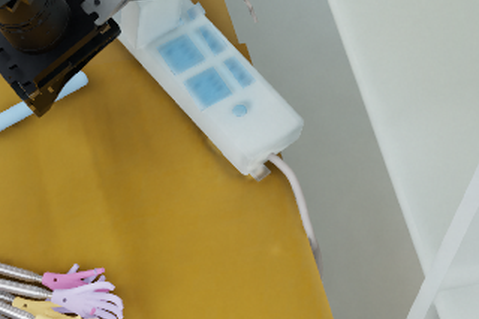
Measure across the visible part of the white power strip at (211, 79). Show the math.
True span ≈ 15.0 cm
Edge pixels: (168, 31), (278, 152)
Span in pixels = √((278 - 168)² + (152 - 31)²) = 164 px
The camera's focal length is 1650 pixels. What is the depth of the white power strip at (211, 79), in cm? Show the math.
Depth = focal length × true span / span in pixels = 1650 × 15.0 / 164 = 150.9 cm
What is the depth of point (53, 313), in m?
1.34
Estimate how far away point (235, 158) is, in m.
1.43
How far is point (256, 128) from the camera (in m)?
1.43
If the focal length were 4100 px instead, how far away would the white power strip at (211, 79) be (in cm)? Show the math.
Depth = focal length × true span / span in pixels = 4100 × 15.0 / 164 = 375.0 cm
